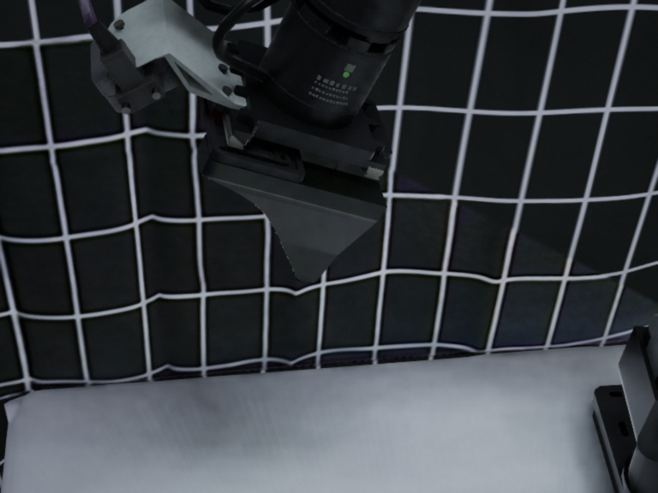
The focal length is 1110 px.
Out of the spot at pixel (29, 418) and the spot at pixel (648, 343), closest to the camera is the spot at pixel (648, 343).
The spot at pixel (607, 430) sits 874 mm from the camera.
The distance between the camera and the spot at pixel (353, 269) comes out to 918 mm.
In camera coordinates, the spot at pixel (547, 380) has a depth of 948 mm.
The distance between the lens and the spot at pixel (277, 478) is 871 mm.
